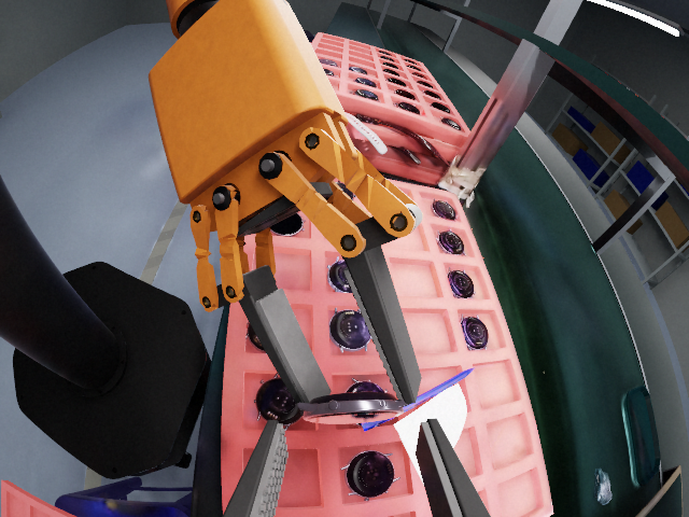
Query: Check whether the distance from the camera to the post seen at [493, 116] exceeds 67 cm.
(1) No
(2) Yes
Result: (1) No
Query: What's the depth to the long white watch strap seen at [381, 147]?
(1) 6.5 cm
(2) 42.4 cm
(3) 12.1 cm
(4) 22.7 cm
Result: (2) 42.4 cm
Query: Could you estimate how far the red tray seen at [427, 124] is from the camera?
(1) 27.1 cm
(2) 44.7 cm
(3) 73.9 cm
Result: (2) 44.7 cm
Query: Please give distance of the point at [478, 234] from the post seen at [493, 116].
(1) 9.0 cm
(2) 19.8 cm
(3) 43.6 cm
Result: (2) 19.8 cm
